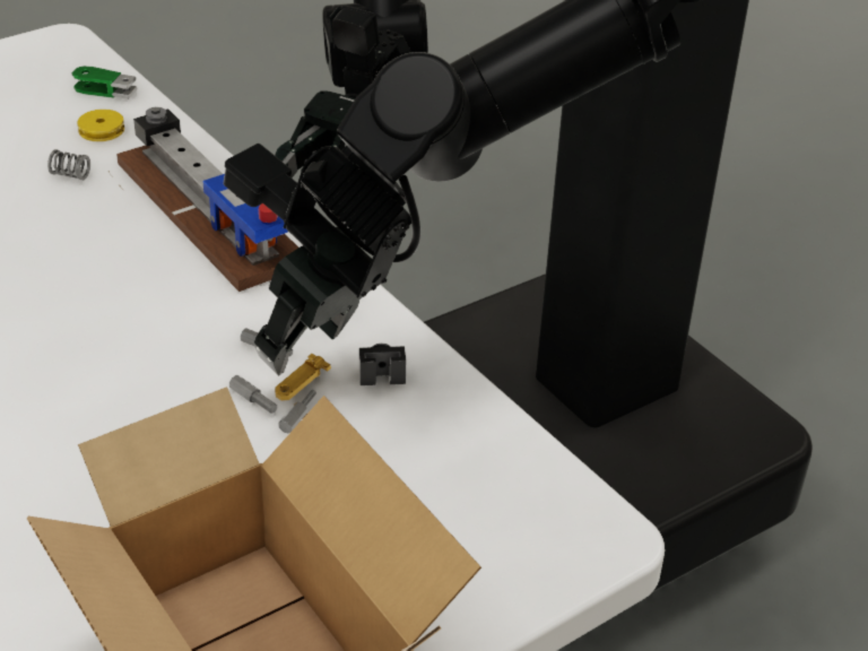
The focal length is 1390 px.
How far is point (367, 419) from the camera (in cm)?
130.3
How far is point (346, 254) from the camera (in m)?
1.201
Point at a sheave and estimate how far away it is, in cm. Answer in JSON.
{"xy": [95, 126], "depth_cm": 168.5}
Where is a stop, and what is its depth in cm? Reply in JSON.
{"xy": [378, 359], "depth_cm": 133.8}
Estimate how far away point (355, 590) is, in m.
1.023
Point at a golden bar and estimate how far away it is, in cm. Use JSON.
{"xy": [296, 380], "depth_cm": 132.8}
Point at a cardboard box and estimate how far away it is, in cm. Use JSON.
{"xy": [304, 515], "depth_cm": 106.4}
